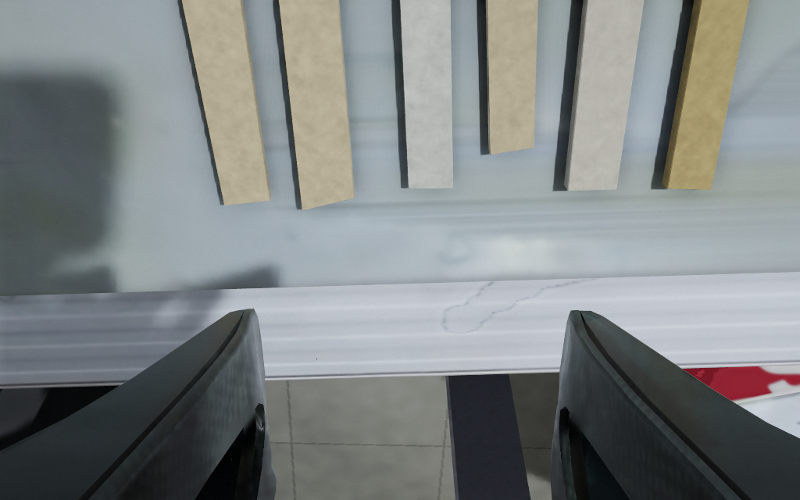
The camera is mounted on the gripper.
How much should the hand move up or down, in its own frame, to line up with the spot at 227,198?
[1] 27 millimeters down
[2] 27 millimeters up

1

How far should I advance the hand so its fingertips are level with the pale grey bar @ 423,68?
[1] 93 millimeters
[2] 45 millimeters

1

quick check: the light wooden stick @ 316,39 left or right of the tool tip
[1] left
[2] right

1

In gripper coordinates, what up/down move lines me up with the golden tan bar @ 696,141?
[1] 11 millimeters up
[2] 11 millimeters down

2

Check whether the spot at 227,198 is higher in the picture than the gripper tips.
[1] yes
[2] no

1

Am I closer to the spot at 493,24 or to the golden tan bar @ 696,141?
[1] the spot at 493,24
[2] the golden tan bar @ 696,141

1

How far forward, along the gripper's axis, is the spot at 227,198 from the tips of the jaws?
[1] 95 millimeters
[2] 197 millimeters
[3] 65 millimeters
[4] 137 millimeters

1

